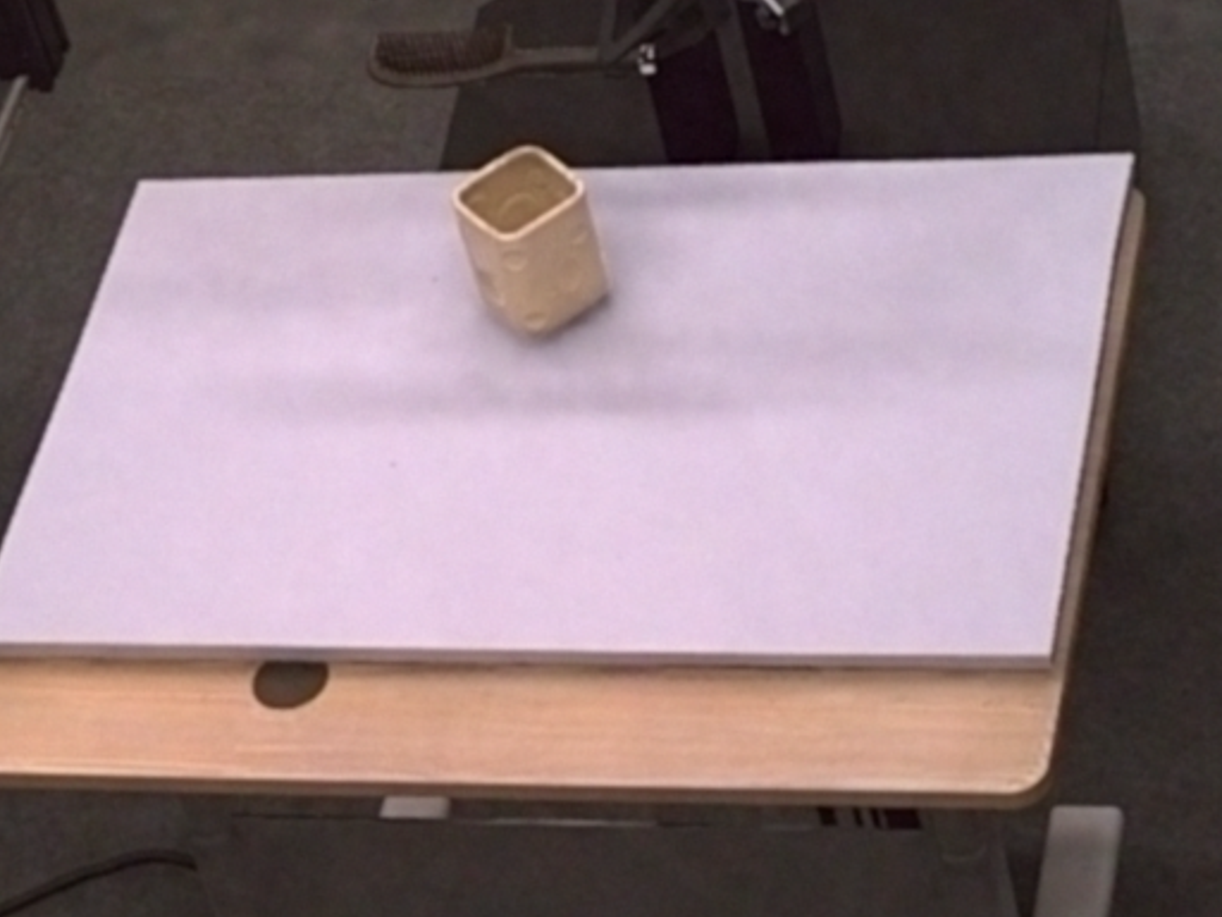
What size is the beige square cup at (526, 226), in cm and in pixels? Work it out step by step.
Physical span ≈ 13.4 cm
Edges: (506, 155), (556, 326)
Span in pixels = √((556 - 506)² + (326 - 155)²) = 178 px
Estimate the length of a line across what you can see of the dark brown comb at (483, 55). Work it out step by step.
Physical span ≈ 21.4 cm
Edges: (365, 62), (653, 46)
Span in pixels = √((653 - 365)² + (62 - 46)²) = 288 px
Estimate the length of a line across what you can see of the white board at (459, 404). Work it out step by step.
Physical span ≈ 79.6 cm
Edges: (60, 399), (1095, 414)
Span in pixels = √((1095 - 60)² + (414 - 399)²) = 1035 px
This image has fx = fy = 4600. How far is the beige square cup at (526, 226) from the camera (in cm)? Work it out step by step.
Distance from the camera = focal length · physical span / span in pixels = 4600 · 13.4 / 178 = 346.3 cm
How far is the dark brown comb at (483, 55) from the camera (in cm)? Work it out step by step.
Distance from the camera = focal length · physical span / span in pixels = 4600 · 21.4 / 288 = 341.8 cm
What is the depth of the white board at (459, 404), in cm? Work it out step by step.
Distance from the camera = focal length · physical span / span in pixels = 4600 · 79.6 / 1035 = 353.8 cm
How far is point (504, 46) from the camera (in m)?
3.32
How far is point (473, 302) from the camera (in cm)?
350.7
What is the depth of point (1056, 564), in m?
3.17
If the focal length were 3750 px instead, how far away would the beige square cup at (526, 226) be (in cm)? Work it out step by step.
Distance from the camera = focal length · physical span / span in pixels = 3750 · 13.4 / 178 = 282.3 cm
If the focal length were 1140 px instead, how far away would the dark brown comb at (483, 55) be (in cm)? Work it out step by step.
Distance from the camera = focal length · physical span / span in pixels = 1140 · 21.4 / 288 = 84.7 cm
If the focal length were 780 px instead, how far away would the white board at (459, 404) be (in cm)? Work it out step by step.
Distance from the camera = focal length · physical span / span in pixels = 780 · 79.6 / 1035 = 60.0 cm
